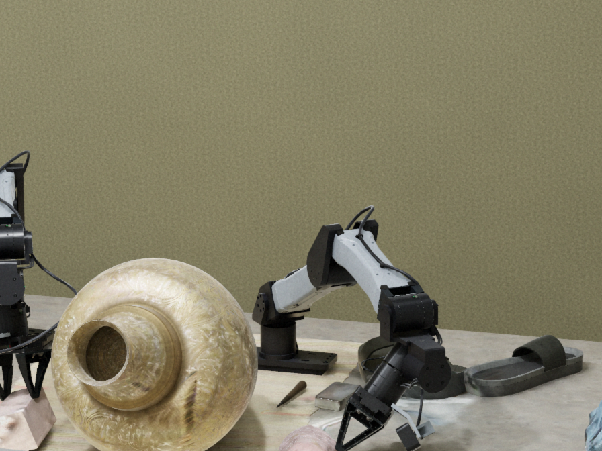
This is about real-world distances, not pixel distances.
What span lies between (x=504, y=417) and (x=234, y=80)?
0.89m

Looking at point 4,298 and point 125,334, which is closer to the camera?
point 125,334

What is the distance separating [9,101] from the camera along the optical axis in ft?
17.24

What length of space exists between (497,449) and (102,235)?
43.70 inches

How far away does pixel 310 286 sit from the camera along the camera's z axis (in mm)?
4665

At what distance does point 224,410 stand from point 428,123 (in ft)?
3.08

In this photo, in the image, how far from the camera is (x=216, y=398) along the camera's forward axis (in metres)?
4.25

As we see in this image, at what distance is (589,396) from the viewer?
185.79 inches

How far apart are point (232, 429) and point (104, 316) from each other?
0.42 metres

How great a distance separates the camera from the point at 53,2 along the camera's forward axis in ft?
16.99

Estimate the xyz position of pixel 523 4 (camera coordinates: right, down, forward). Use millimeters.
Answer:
(390, -388, 4908)

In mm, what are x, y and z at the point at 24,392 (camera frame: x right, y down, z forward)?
(-449, 271, 4538)

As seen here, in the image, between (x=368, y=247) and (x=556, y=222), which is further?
(x=556, y=222)

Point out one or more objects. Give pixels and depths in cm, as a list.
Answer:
- dark slipper (507,378): 475.0 cm
- golden vase (119,374): 410.6 cm

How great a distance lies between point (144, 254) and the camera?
5251mm

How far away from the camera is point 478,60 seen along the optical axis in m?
4.96

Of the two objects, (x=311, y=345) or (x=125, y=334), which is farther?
(x=311, y=345)

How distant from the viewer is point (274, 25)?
16.594 ft
